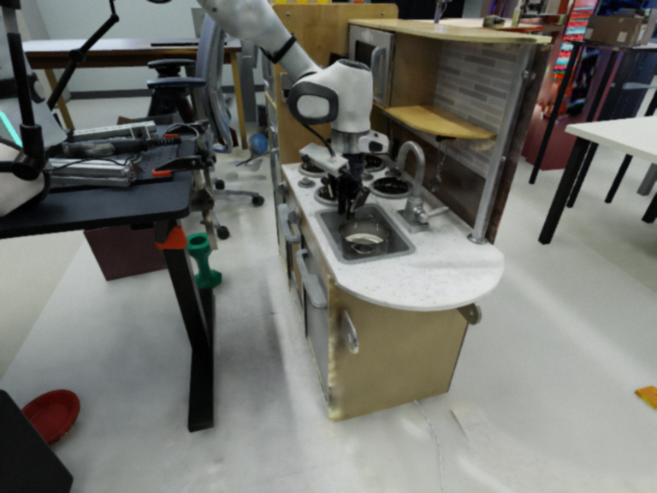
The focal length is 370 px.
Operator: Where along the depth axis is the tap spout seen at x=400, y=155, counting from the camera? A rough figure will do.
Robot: about 91 cm
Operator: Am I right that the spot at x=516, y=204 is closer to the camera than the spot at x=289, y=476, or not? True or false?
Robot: false
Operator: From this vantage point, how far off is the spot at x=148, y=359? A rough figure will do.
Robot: about 129 cm
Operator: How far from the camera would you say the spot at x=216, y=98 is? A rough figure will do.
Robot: about 167 cm
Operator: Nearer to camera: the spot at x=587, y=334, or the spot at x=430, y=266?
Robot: the spot at x=430, y=266
